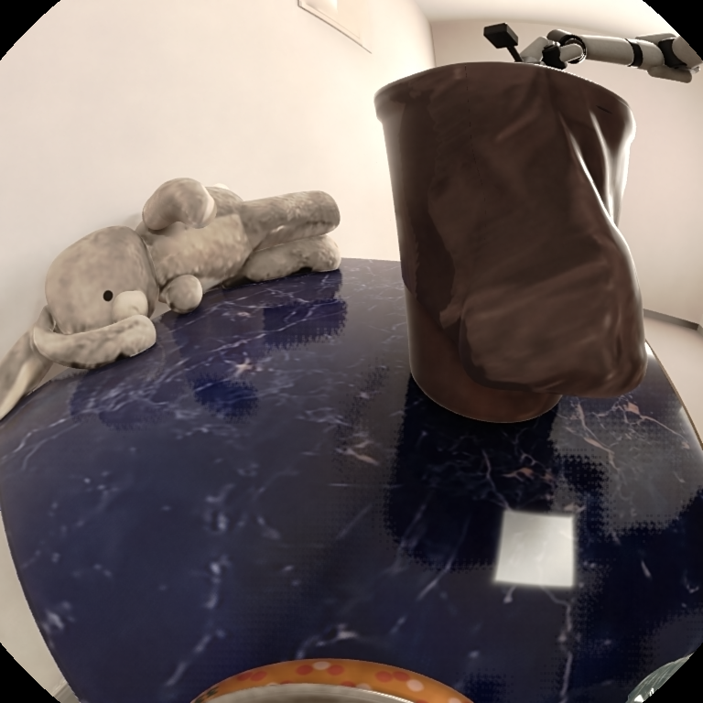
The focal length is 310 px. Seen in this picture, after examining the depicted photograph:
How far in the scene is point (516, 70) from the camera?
0.307 ft

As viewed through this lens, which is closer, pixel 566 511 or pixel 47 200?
pixel 566 511

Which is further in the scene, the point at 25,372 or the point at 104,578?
the point at 25,372

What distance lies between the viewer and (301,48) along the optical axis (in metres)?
0.729

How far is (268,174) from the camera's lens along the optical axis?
31.88 inches

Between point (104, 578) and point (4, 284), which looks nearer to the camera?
point (104, 578)

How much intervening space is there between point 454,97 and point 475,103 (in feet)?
0.042

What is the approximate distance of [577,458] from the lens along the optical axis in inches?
7.36

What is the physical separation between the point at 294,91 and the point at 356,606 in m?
1.207

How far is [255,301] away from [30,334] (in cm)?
40.0

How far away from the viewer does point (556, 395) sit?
21.7 centimetres

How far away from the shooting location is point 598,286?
0.110 metres

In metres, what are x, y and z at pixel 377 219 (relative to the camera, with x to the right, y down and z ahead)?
(0.134, -0.678, 1.513)

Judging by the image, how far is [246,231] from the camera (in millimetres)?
564

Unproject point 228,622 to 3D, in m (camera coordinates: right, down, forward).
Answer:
(-0.064, 0.142, 0.112)

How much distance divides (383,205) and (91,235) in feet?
4.734

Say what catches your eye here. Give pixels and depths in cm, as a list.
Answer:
- grey plush rabbit toy (234,244): 55.3 cm

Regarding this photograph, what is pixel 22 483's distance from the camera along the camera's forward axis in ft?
0.547
